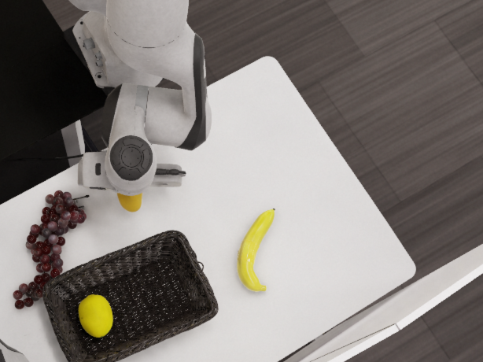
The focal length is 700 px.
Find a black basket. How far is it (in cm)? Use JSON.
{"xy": [83, 280], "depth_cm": 137.9}
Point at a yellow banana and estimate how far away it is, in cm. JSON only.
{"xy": [246, 256], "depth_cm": 142.6}
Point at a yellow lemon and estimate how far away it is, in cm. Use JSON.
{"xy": [97, 320], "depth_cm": 133.9}
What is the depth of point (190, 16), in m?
2.445
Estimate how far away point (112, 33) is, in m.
0.952
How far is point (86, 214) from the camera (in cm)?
146.4
